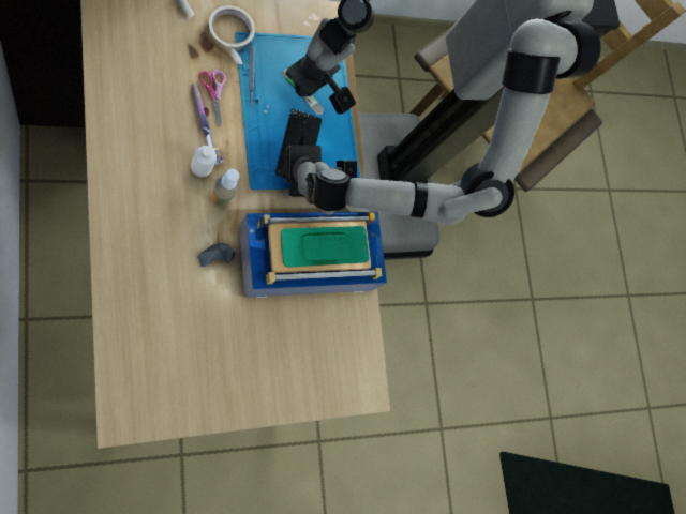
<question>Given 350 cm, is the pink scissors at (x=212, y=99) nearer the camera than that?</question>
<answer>yes</answer>
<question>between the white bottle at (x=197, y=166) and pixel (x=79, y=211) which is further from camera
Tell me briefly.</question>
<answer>That would be pixel (x=79, y=211).</answer>
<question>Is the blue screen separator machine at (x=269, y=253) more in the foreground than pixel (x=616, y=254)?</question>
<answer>yes</answer>
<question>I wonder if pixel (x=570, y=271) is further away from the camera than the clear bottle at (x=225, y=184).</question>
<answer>yes</answer>
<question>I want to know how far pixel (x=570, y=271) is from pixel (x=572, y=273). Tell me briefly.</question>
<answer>About 1 cm apart.</answer>
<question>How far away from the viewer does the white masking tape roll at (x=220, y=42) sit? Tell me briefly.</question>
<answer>I'd say 158 cm.</answer>
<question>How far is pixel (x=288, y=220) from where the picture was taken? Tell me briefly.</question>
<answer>Pixel (x=288, y=220) sits about 143 cm away.</answer>
